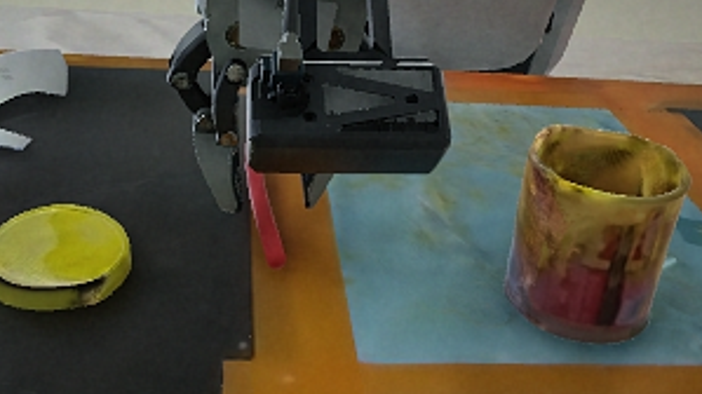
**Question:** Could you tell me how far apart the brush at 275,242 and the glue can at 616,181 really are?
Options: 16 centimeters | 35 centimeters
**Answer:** 16 centimeters

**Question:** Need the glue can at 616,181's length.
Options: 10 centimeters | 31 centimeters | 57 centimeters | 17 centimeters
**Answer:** 10 centimeters

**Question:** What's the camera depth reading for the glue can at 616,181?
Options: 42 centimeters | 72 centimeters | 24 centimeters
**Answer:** 42 centimeters

